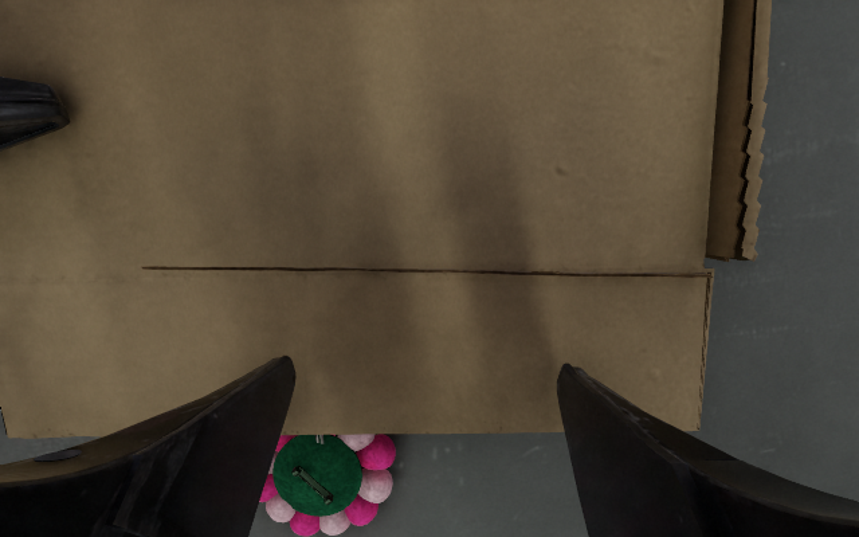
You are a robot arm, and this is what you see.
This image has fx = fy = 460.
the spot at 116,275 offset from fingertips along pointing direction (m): 0.026
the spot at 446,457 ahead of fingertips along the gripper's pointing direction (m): 0.014
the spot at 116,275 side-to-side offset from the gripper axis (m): left: 0.108
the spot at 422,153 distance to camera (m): 0.152
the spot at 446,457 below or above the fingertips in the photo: below
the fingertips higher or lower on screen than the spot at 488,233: lower
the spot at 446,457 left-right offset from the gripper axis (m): right: 0.009
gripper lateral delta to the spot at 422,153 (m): left: 0.003
